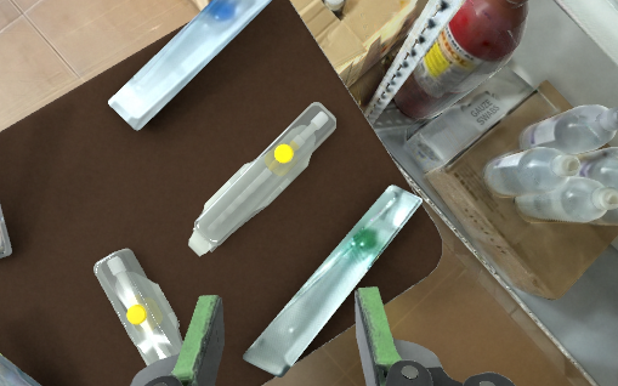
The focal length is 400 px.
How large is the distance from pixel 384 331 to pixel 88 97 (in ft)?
0.82

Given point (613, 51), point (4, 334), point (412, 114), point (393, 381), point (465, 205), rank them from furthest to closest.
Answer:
point (412, 114)
point (465, 205)
point (613, 51)
point (4, 334)
point (393, 381)

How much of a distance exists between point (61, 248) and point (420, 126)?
2.701 feet

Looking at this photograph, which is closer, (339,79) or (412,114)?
(339,79)

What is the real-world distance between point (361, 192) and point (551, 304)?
0.87 metres

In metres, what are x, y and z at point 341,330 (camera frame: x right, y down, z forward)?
(0.022, 0.091, 0.265)

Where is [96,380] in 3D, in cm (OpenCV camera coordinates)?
(-13.6, 12.1, 25.9)

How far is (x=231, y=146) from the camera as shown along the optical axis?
0.889 feet

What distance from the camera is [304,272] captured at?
26.6 cm

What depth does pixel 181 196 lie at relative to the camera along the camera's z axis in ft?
0.88

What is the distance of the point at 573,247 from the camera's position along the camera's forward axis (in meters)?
0.77

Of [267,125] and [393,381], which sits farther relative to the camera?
[267,125]

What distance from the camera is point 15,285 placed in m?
0.26

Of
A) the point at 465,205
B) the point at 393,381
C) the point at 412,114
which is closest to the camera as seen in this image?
the point at 393,381

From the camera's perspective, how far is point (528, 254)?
77.2cm

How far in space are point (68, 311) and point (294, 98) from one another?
0.20m

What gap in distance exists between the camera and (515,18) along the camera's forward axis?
0.55 metres

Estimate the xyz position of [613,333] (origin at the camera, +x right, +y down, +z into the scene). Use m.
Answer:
(0.703, 0.322, 0.916)

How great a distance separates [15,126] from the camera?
0.27 metres

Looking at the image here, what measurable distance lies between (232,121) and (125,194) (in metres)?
0.09

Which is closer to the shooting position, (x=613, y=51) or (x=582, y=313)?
(x=613, y=51)

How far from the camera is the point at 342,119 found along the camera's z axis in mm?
274

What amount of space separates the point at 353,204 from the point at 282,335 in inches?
3.76
